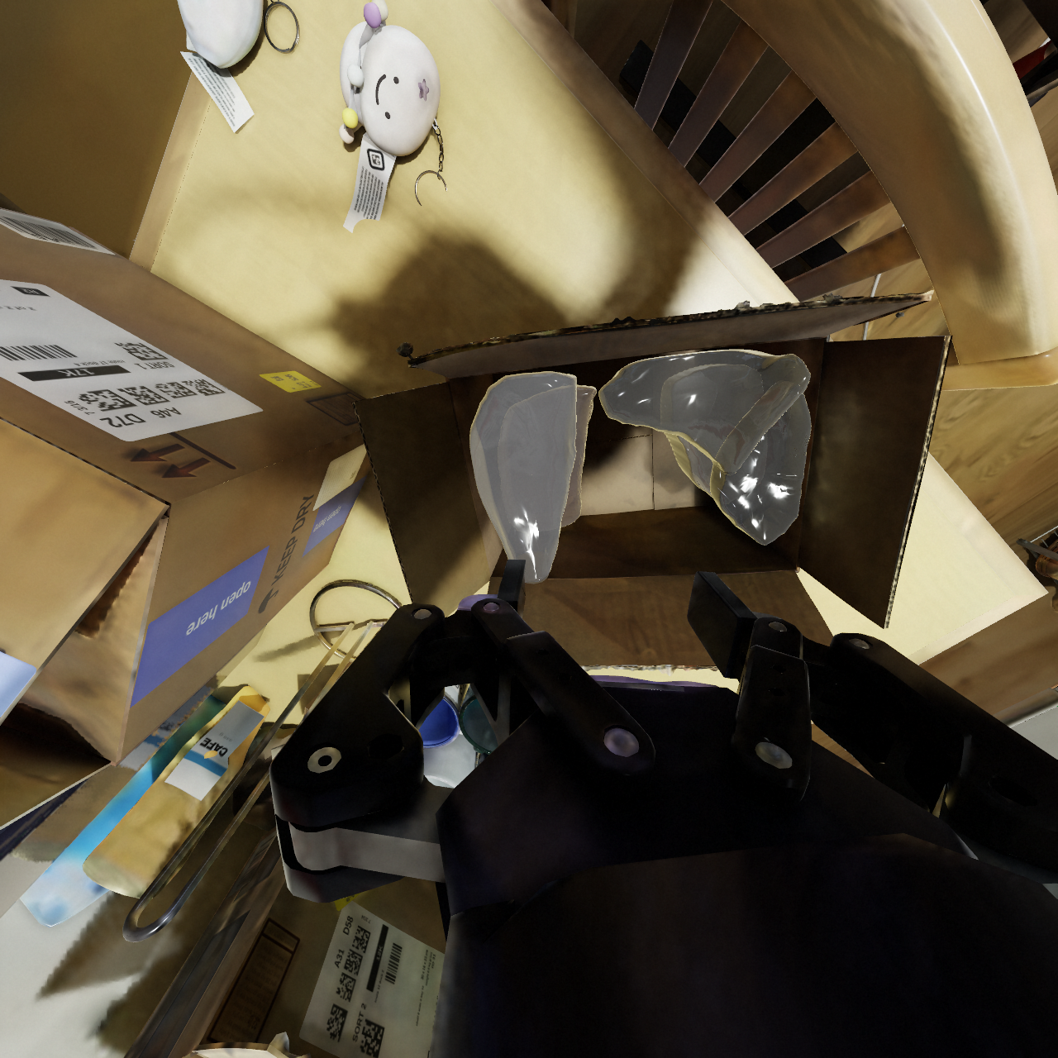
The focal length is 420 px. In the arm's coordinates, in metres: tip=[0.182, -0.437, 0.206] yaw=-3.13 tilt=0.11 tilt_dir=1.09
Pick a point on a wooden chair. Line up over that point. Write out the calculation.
Wooden chair: at (988, 202)
Where the gripper would land: (586, 442)
Offset right in the image ≈ 0.214 m
Offset up in the image ≈ 0.177 m
Image right, in the arm's axes = (cos(yaw), sin(yaw)) = (cos(-3.13), sin(-3.13)) = (-1.000, -0.012)
Image up, in the arm's axes = (-sin(yaw), cos(yaw)) = (0.012, -1.000)
Move = offset right × image right + offset up × image up = 0.214 × (-1.000, -0.012) + 0.177 × (0.012, -1.000) = (-0.212, -0.180) m
Goal = tip + move = (0.182, -0.437) + (-0.212, -0.180) = (-0.030, -0.617) m
Length of the move = √((-0.212)² + (-0.180)²) = 0.278 m
Lined up already (within 0.02 m)? 0.278 ≥ 0.02, so no
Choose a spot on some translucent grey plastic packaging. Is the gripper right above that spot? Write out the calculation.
Translucent grey plastic packaging: at (764, 421)
Where the gripper would land: (586, 442)
Offset right in the image ≈ 0.098 m
Offset up in the image ≈ 0.052 m
Image right, in the arm's axes = (cos(yaw), sin(yaw)) = (cos(-3.13), sin(-3.13)) = (-1.000, -0.012)
Image up, in the arm's axes = (-sin(yaw), cos(yaw)) = (0.012, -1.000)
Move = offset right × image right + offset up × image up = 0.098 × (-1.000, -0.012) + 0.052 × (0.012, -1.000) = (-0.097, -0.053) m
Goal = tip + move = (0.182, -0.437) + (-0.097, -0.053) = (0.085, -0.490) m
Length of the move = √((-0.097)² + (-0.053)²) = 0.111 m
Lined up (within 0.02 m)? 0.111 ≥ 0.02, so no
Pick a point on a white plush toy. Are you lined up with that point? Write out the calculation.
White plush toy: at (390, 96)
Where the gripper would land: (586, 442)
Offset right in the image ≈ -0.160 m
Offset up in the image ≈ 0.238 m
Image right, in the arm's axes = (cos(yaw), sin(yaw)) = (cos(-3.13), sin(-3.13)) = (-1.000, -0.012)
Image up, in the arm's axes = (-sin(yaw), cos(yaw)) = (0.012, -1.000)
Move = offset right × image right + offset up × image up = -0.160 × (-1.000, -0.012) + 0.238 × (0.012, -1.000) = (0.163, -0.236) m
Goal = tip + move = (0.182, -0.437) + (0.163, -0.236) = (0.345, -0.673) m
Length of the move = √(0.163² + (-0.236)²) = 0.287 m
Lined up (within 0.02 m)? 0.287 ≥ 0.02, so no
